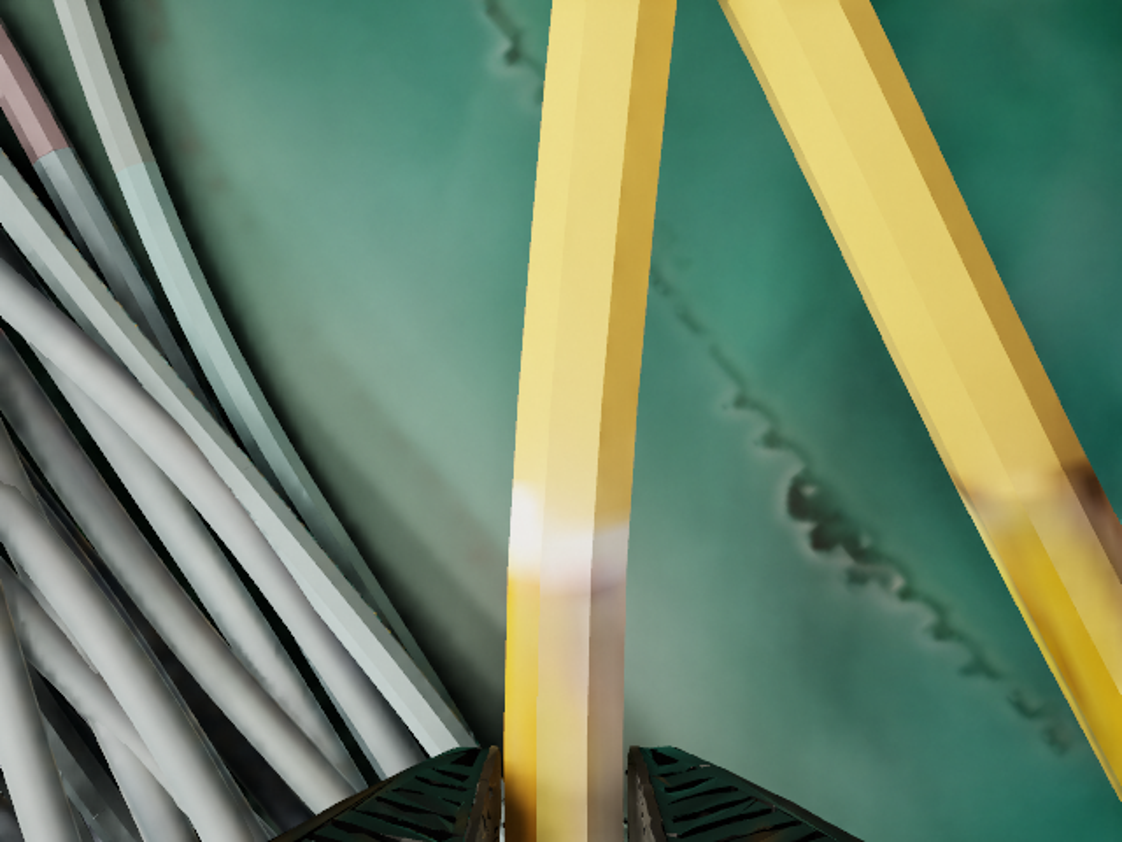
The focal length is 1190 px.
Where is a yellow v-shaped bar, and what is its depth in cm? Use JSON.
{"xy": [565, 307], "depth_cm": 12.4}
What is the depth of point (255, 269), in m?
0.185
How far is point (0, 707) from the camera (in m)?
0.161
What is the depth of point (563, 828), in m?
0.125
